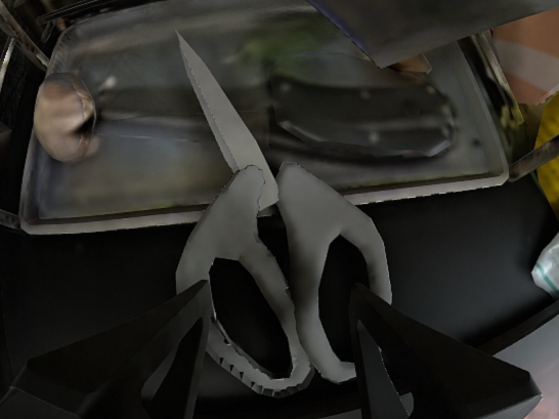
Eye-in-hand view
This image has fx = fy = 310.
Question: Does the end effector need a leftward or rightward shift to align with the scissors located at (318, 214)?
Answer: right

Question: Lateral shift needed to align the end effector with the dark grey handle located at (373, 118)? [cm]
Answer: right 5.0

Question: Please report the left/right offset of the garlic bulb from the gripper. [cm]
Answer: left 12.4

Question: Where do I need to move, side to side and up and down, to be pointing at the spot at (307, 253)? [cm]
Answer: right 1.1, up 0.7

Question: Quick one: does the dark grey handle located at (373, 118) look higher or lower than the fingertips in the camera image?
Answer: higher

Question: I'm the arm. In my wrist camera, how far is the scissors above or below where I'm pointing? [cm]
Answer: up 2.0

